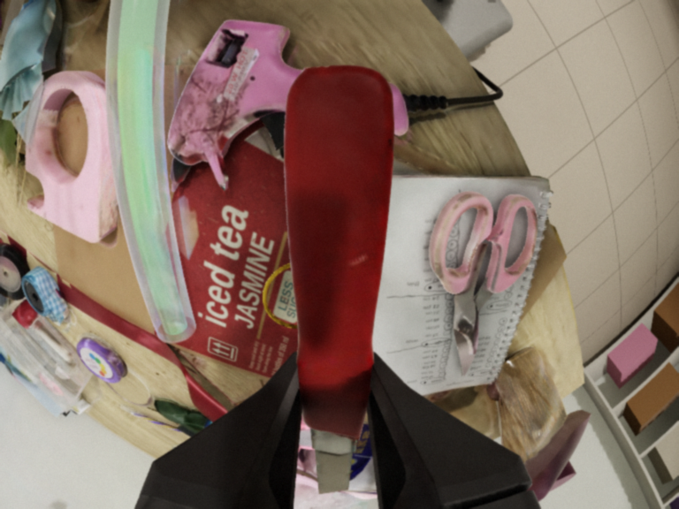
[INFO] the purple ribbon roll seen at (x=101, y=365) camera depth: 24.1 centimetres
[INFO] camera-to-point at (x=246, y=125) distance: 14.2 centimetres
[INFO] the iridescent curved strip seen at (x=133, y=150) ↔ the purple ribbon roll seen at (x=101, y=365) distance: 26.8 centimetres
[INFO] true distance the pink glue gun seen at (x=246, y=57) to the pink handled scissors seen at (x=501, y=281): 20.7 centimetres
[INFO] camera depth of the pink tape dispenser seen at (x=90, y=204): 14.8 centimetres
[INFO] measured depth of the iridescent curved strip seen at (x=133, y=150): 12.7 centimetres
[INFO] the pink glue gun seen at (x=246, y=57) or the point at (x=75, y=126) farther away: The point at (x=75, y=126)
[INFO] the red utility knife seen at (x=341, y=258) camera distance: 7.9 centimetres
